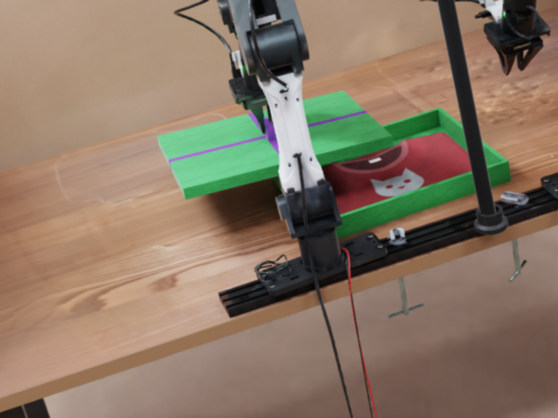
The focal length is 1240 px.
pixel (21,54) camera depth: 8.1 ft
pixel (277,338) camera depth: 10.5 ft
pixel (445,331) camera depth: 10.2 ft
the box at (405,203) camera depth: 6.8 ft
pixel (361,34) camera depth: 8.8 ft
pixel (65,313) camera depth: 6.6 ft
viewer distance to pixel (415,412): 9.3 ft
